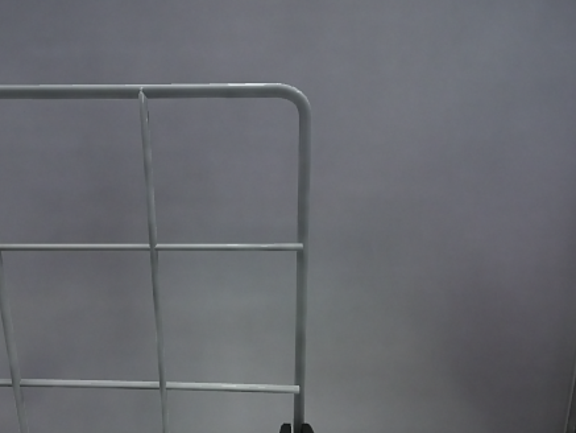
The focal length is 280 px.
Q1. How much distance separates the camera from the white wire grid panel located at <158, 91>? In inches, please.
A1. 3.1 inches.

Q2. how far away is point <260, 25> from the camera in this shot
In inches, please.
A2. 12.0 inches.

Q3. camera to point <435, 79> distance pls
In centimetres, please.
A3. 32.7 centimetres.

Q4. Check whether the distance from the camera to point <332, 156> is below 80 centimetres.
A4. Yes.

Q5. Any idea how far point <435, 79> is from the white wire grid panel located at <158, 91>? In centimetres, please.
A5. 34.7 centimetres.

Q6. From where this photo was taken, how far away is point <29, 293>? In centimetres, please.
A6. 35.9 centimetres.

